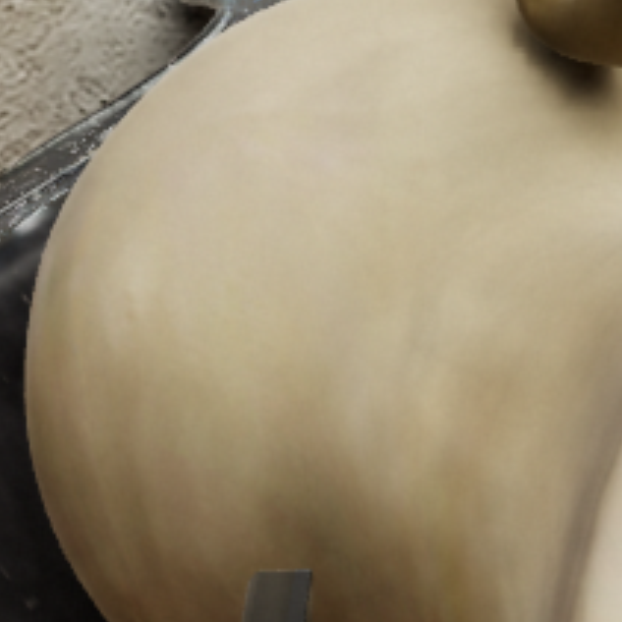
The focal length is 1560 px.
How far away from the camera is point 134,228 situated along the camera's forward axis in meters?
0.277

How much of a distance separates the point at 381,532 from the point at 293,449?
3.2cm

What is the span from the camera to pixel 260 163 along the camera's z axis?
0.874ft

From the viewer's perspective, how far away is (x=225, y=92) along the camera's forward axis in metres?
0.281

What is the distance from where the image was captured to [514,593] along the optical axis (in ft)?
0.553

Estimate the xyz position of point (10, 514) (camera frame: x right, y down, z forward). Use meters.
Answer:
(-0.071, 0.048, 0.371)

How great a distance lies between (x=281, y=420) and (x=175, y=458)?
26 millimetres

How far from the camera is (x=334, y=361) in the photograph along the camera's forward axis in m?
0.240

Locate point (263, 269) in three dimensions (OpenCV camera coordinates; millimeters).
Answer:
(-8, -7, 256)

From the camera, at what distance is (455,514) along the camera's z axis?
0.193m

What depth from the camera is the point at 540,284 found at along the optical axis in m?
0.201

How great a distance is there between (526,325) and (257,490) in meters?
0.073

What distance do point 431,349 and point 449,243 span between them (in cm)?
2.5

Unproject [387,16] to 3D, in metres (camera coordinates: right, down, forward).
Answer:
(0.014, -0.053, 0.282)

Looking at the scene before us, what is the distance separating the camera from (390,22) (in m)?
0.280

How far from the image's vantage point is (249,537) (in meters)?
0.258
